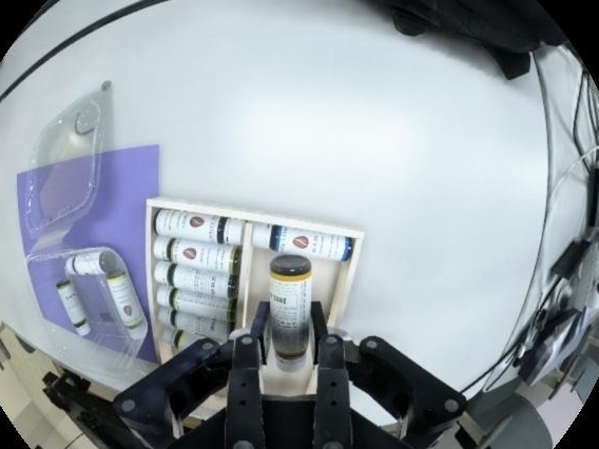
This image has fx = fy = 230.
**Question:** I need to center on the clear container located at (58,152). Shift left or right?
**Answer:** Left!

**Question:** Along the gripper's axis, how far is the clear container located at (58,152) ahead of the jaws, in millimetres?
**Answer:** Close to 49 mm.

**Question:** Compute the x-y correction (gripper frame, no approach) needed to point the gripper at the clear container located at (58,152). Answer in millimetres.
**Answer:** It's 270 mm to the left and 140 mm up in the gripper's frame.

